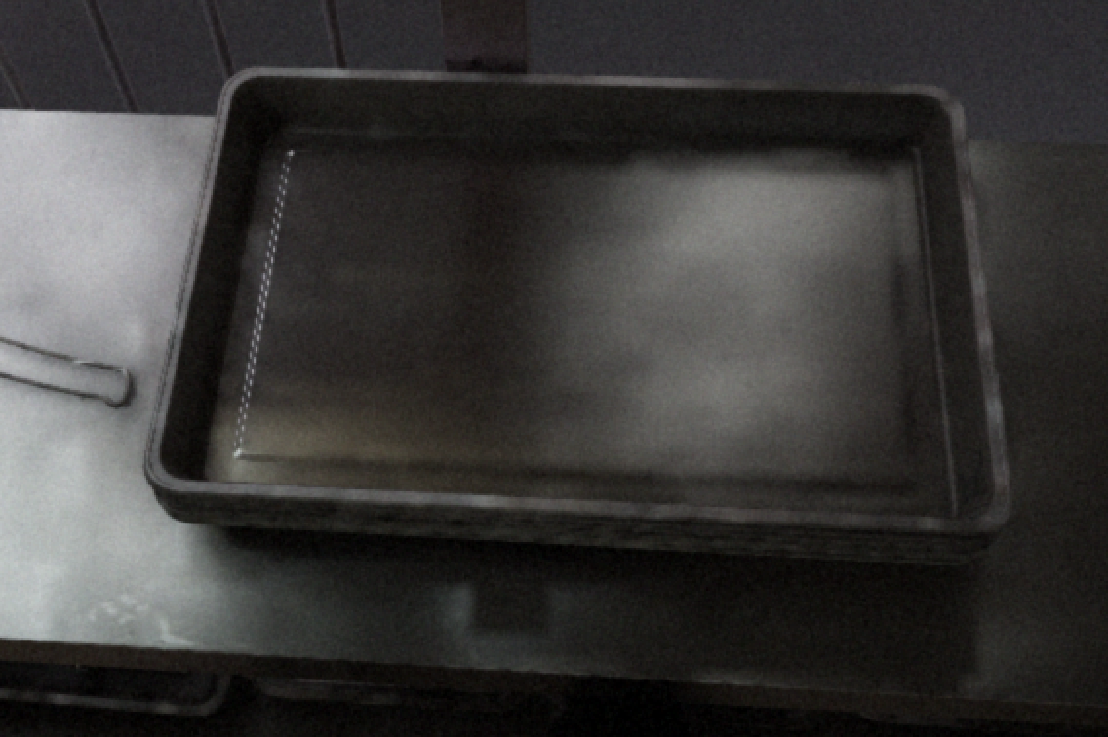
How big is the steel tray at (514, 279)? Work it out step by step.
True size: about 60.6 cm
Edge pixels: (183, 272), (988, 312)
Size in the image = sqrt((988 - 183)^2 + (312 - 272)^2) = 806 px
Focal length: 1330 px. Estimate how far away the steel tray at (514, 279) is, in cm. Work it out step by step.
Depth = focal length * true size / size in the image = 1330 * 60.6 / 806 = 100.0 cm
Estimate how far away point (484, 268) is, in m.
1.05
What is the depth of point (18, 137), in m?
1.20
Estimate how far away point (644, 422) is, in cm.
98.5
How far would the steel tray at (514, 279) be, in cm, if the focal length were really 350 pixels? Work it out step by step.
Depth = focal length * true size / size in the image = 350 * 60.6 / 806 = 26.3 cm
